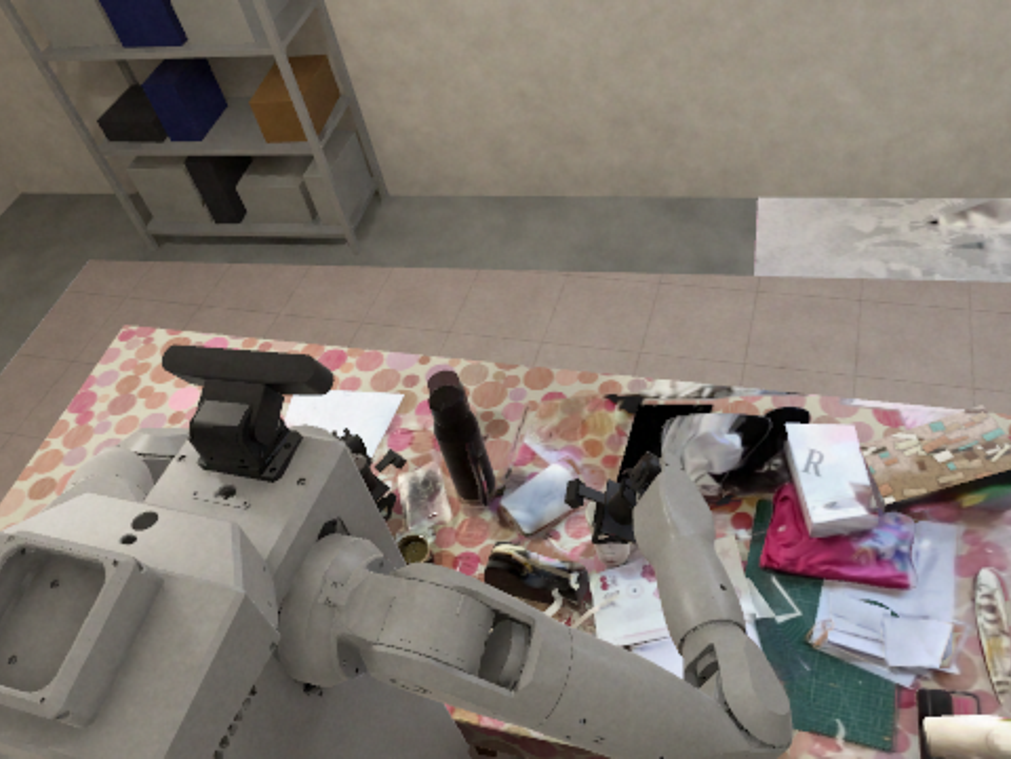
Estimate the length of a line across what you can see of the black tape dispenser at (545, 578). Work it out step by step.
True span ≈ 19.9 cm
Opposite edges: (488, 562), (585, 590)
Apparent span = √((585 − 488)² + (590 − 562)²) = 101 px
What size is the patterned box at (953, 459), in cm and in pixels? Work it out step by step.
True span ≈ 30.1 cm
Opposite edges: (872, 485), (1010, 442)
Apparent span = √((1010 − 872)² + (485 − 442)²) = 145 px
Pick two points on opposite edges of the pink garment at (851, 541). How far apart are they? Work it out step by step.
True span ≈ 27.7 cm
Opposite edges: (769, 525), (911, 554)
Apparent span = √((911 − 769)² + (554 − 525)²) = 145 px
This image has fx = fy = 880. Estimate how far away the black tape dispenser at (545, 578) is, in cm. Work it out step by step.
Depth = focal length × true span ÷ apparent span = 880 × 19.9 ÷ 101 = 173.4 cm
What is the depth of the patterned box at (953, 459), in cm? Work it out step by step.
Depth = focal length × true span ÷ apparent span = 880 × 30.1 ÷ 145 = 182.7 cm
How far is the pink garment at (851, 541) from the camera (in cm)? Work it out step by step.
Depth = focal length × true span ÷ apparent span = 880 × 27.7 ÷ 145 = 168.1 cm
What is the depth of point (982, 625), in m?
1.64
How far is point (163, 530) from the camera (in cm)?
78.9
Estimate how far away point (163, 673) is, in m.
0.70
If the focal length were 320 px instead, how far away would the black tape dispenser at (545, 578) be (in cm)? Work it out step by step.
Depth = focal length × true span ÷ apparent span = 320 × 19.9 ÷ 101 = 63.0 cm
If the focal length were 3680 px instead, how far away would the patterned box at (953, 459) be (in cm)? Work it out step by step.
Depth = focal length × true span ÷ apparent span = 3680 × 30.1 ÷ 145 = 763.9 cm
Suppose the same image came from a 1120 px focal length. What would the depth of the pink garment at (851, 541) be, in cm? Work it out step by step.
Depth = focal length × true span ÷ apparent span = 1120 × 27.7 ÷ 145 = 214.0 cm
